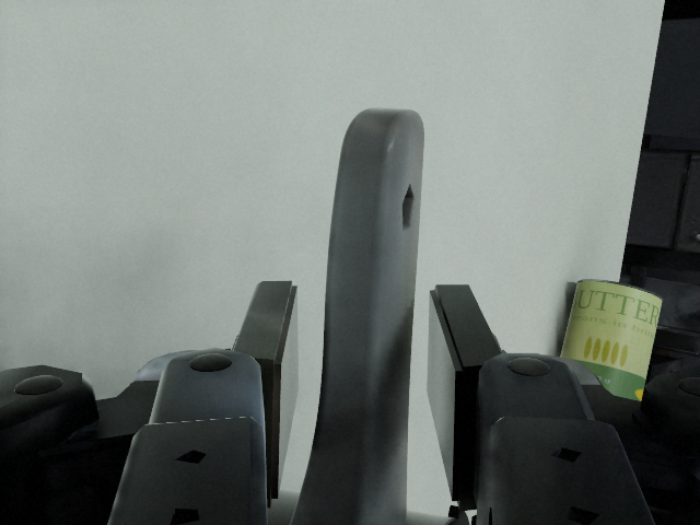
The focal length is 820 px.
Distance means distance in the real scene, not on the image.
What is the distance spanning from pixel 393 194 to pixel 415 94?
175 millimetres

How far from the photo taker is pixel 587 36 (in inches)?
16.05

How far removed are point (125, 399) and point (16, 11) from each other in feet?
0.316

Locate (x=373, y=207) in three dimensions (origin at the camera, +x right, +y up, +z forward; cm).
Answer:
(0.3, 0.8, 11.5)

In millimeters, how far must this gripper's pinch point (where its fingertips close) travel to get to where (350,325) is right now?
25

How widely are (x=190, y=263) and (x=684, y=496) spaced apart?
14.3 cm

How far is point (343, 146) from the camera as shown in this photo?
0.117 metres

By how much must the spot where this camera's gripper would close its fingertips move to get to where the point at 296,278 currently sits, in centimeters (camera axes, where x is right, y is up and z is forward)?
(-1.8, 0.9, 9.9)

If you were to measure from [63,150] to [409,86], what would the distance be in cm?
13.9

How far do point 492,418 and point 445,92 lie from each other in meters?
0.230

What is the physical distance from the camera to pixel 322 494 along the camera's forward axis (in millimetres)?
125

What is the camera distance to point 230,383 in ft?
0.304

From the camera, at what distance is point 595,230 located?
0.457m

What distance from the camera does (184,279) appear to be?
0.678ft

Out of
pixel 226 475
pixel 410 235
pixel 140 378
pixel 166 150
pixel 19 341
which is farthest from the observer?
pixel 166 150

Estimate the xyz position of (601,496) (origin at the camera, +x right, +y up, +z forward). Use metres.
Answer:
(0.019, -0.018, 0.063)

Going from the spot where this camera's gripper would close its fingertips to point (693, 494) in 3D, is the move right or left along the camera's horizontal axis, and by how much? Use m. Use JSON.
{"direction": "right", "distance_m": 0.035}

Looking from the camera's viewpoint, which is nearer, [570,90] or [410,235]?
[410,235]

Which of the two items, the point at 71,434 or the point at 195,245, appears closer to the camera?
the point at 71,434

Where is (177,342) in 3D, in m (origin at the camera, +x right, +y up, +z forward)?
(-0.043, -0.020, 0.208)

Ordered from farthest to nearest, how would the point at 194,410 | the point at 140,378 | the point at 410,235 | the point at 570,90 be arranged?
the point at 570,90, the point at 410,235, the point at 140,378, the point at 194,410

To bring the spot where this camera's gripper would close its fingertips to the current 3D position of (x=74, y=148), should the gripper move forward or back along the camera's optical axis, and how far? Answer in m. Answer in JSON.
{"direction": "forward", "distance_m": 0.031}

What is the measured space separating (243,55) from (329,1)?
40 millimetres

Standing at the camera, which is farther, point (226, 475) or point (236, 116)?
point (236, 116)

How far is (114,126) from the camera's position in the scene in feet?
0.600

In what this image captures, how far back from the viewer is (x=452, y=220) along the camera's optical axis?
1.044 ft

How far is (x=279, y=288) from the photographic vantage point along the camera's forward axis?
13.6 centimetres
